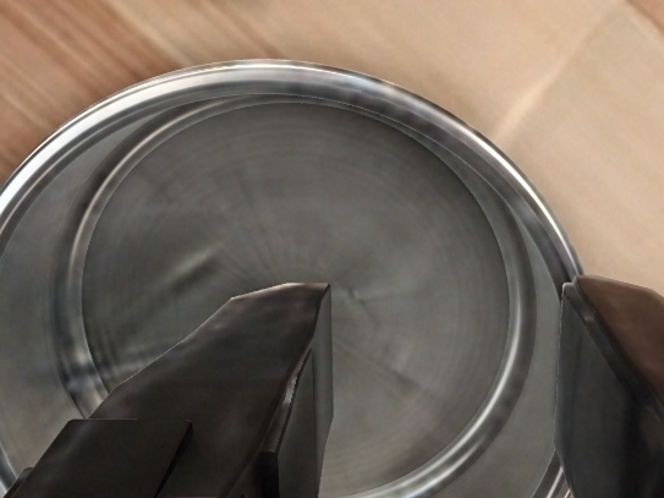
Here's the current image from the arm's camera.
Q1. Looking at the image, is the spot at <296, 235> situated on the gripper's left or right? Tell me briefly.
A1. From what I can see, left.

Q2. Looking at the image, is the spot at <223, 141> situated on the gripper's left or right? Tell me briefly.
A2. From what I can see, left.

Q3. find the forward offset of the spot at <296, 235> from the fingertips along the gripper's axis
Tell me briefly.
A3. 3.9cm from the fingertips.

Q4. The spot at <223, 141>: still ahead of the fingertips after they advance 2cm in the direction they face?
A4. yes

Q5. In the wrist cam view, is the spot at <223, 141> up or down from where the gripper points, and by how much? Tell me briefly.
A5. 1.9cm up in the tool frame.

